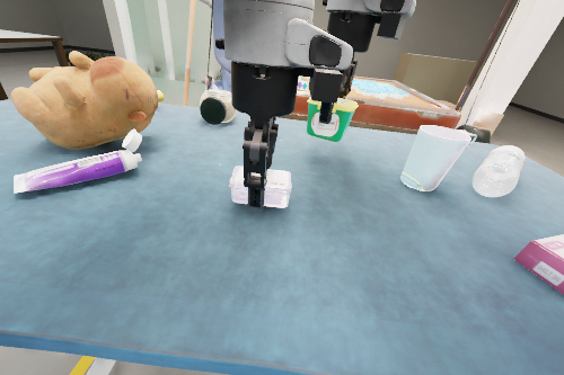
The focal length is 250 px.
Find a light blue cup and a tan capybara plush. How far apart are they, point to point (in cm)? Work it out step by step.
Light blue cup: at (430, 164), depth: about 42.2 cm
Tan capybara plush: at (85, 94), depth: about 40.6 cm
Offset across the image: about 58.7 cm
Depth offset = 42.2 - 40.6 = 1.6 cm
Total distance = sqrt(offset across the image^2 + depth offset^2) = sqrt(58.7^2 + 1.6^2) = 58.7 cm
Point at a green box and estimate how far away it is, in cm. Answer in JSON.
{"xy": [342, 118], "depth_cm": 45.5}
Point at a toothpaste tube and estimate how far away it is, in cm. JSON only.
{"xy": [62, 175], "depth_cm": 34.4}
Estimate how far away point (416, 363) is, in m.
0.21
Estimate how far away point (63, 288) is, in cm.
23.0
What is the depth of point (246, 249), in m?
0.29
